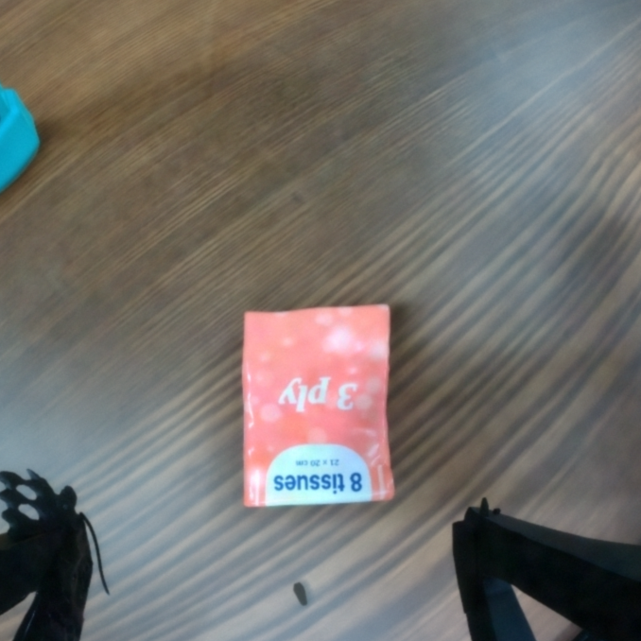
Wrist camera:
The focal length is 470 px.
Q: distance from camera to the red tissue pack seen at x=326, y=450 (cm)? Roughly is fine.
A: About 17 centimetres
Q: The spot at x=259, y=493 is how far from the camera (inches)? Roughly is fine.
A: About 6 inches
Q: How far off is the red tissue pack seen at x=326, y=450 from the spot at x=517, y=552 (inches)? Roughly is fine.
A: About 4 inches
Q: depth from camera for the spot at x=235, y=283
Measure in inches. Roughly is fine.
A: About 8 inches
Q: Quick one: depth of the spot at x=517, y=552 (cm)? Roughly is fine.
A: About 7 centimetres
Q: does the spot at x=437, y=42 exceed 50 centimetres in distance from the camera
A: No
